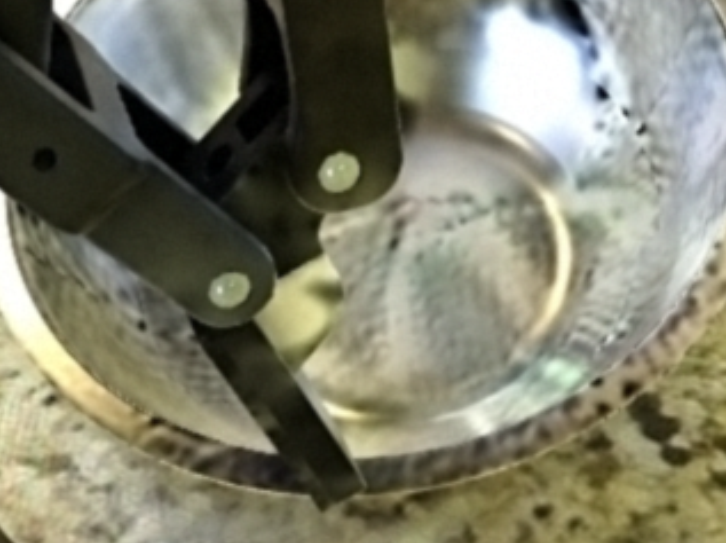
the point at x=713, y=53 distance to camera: 24.5 centimeters.
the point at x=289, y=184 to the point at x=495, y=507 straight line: 9.9 centimeters.
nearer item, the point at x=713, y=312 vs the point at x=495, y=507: The point at x=713, y=312.
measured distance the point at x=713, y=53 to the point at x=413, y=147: 7.3 centimeters.
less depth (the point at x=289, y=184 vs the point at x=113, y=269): The point at x=289, y=184.
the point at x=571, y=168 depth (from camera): 28.4 centimeters.
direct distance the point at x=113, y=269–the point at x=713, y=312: 11.4 centimeters.
